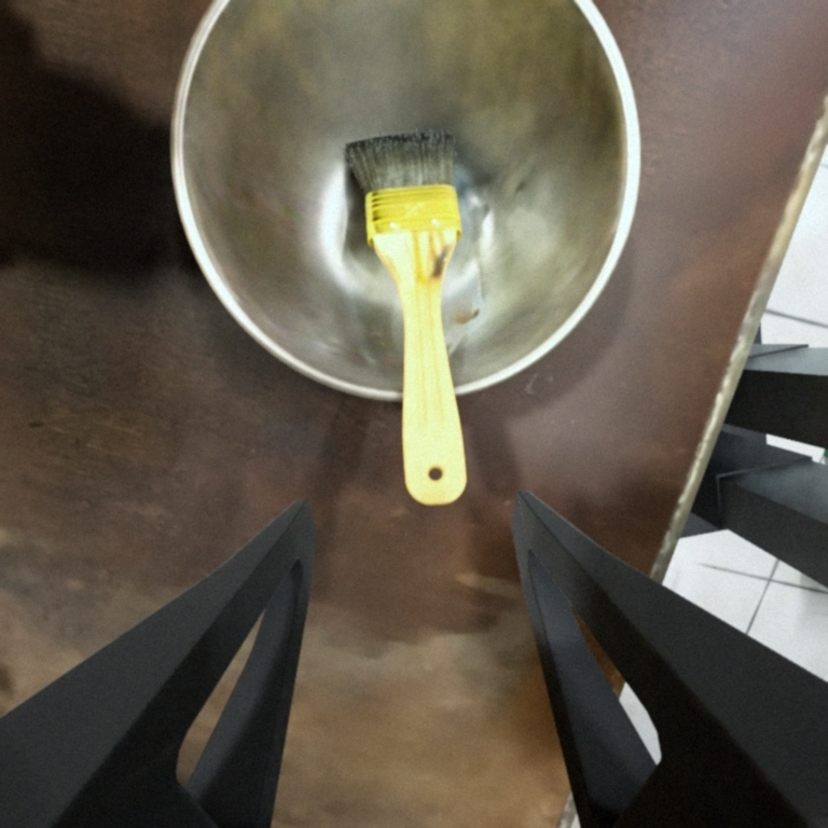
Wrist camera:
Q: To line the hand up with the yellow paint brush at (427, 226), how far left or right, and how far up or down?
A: 0.009 metres right, then 0.057 metres up
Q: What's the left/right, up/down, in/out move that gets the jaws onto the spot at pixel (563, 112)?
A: 0.067 metres right, then 0.100 metres up, then 0.131 metres forward
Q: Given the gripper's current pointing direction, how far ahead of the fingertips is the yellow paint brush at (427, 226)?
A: 0.121 metres
